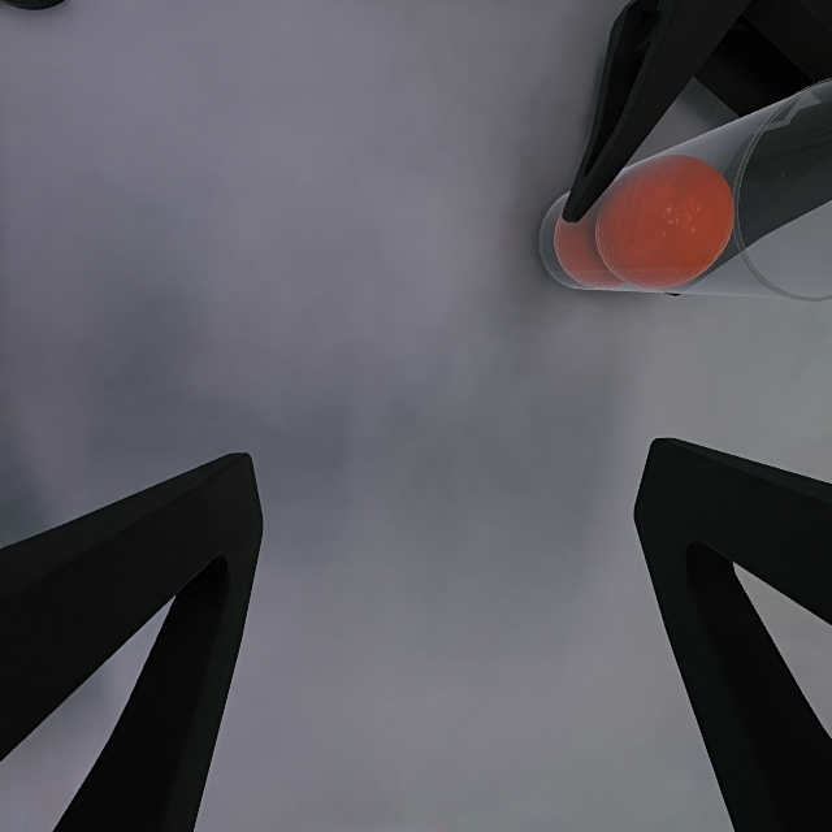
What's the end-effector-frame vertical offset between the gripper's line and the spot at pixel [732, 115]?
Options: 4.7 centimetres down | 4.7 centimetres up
4.7 centimetres up
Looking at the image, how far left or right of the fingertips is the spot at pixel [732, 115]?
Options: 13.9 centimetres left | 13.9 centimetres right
13.9 centimetres right
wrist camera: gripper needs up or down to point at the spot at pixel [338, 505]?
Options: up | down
down
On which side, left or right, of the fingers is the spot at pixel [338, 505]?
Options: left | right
left
